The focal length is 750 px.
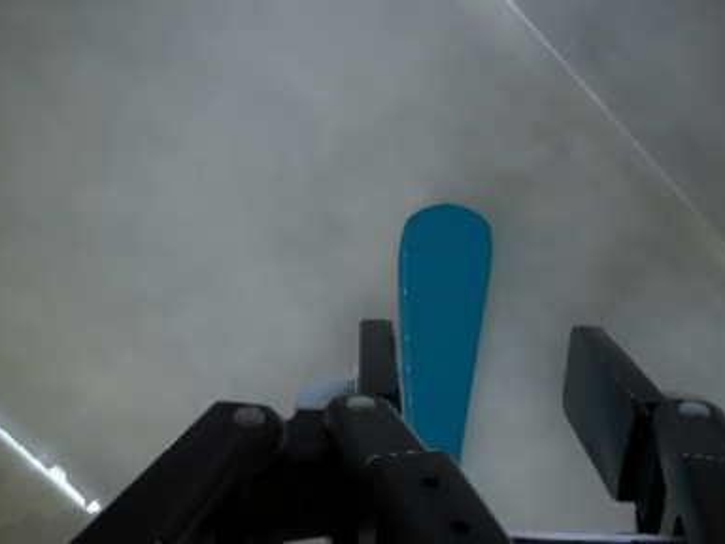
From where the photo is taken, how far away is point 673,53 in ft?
0.56

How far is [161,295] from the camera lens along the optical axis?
0.19 m

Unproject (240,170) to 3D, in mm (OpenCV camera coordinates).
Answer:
(-31, -26, 188)

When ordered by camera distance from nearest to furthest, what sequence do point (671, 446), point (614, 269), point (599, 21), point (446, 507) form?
point (446, 507) < point (671, 446) < point (599, 21) < point (614, 269)

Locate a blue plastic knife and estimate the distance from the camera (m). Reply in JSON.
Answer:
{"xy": [438, 340], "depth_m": 0.192}

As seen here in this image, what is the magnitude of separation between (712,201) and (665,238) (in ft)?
0.05

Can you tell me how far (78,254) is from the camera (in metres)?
0.19

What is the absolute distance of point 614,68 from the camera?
18.0 cm

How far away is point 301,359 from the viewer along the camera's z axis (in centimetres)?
19.7

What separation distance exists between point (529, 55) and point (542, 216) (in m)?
0.04

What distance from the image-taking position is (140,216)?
0.19 m

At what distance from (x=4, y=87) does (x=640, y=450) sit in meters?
0.17

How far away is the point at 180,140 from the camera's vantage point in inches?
7.32

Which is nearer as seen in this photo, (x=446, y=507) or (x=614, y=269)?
(x=446, y=507)

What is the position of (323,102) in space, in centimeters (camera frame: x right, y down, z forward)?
(-1.0, -4.2, 18.6)

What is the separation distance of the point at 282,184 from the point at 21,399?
0.293 feet

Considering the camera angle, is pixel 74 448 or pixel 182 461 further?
pixel 74 448

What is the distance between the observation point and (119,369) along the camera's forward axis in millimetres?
195
